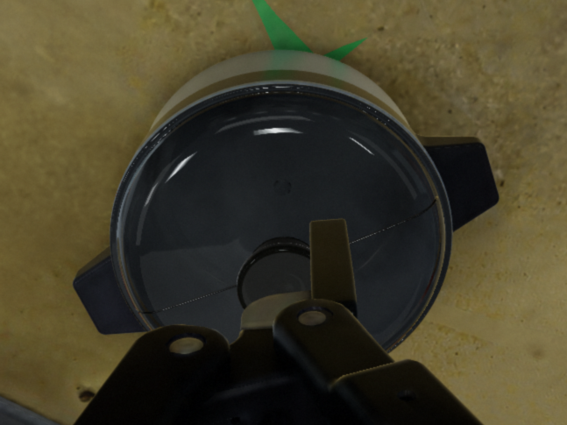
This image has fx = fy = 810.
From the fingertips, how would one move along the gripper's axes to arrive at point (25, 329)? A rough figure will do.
0.17 meters to the left; 0.12 meters down; 0.17 meters forward.
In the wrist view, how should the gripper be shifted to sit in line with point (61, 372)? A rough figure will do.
0.15 meters to the left; 0.14 meters down.
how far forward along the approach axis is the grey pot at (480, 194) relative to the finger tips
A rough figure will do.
0.12 meters.
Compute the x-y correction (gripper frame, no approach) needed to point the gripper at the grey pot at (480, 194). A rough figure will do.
0.03 meters to the right; 0.03 meters down.
